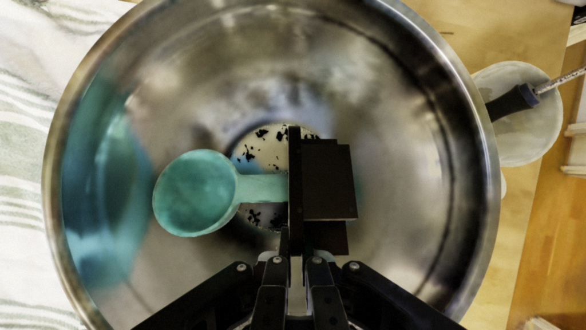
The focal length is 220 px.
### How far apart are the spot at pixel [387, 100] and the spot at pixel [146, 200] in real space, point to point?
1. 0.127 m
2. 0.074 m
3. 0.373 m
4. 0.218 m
4.

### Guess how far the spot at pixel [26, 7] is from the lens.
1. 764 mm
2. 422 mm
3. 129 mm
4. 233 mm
4.

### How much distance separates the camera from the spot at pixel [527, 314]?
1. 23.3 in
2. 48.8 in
2.

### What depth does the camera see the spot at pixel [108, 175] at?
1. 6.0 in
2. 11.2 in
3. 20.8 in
1.

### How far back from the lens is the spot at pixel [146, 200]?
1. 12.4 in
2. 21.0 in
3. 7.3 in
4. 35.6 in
3.

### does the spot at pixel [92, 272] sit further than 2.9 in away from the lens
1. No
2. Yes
2.

